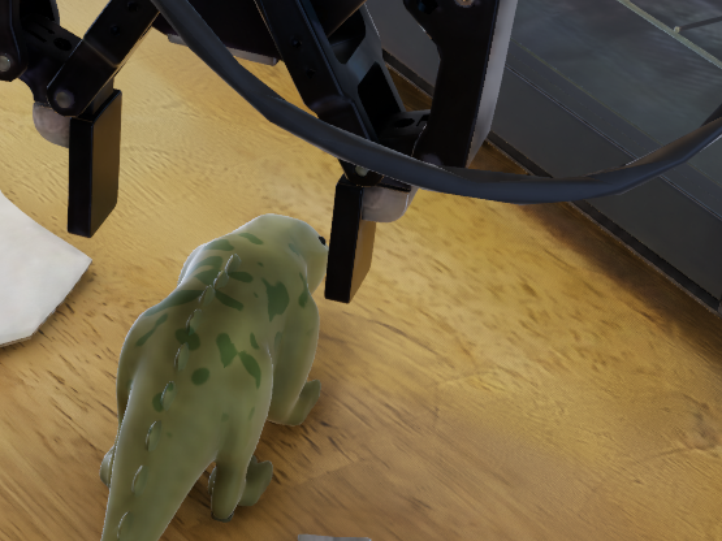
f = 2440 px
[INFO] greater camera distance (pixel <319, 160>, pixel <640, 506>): Pixel <319, 160>.
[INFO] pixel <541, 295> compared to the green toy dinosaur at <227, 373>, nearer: The green toy dinosaur at <227, 373>.
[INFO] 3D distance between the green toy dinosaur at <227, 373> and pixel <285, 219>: 8.5 centimetres.
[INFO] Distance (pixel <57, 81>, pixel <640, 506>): 20.9 centimetres.
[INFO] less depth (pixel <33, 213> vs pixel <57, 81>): Pixel <57, 81>.
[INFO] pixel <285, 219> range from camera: 73.0 centimetres.
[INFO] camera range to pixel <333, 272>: 65.3 centimetres.
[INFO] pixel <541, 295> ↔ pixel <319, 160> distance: 10.5 centimetres.
